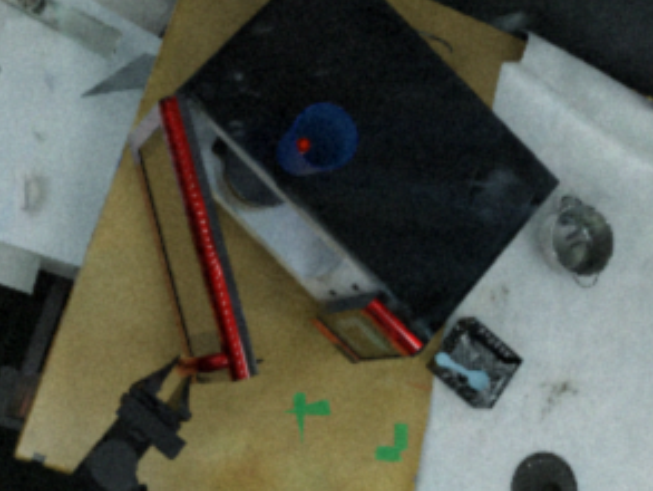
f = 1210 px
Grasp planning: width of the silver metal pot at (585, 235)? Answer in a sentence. The width of the silver metal pot at (585, 235) is 0.13 meters.
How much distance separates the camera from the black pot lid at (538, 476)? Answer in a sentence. The black pot lid at (538, 476) has a depth from the camera of 1.96 meters.
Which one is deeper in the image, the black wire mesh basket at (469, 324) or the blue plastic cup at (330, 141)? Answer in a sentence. Comparing the blue plastic cup at (330, 141) with the black wire mesh basket at (469, 324), the object at greater depth is the black wire mesh basket.
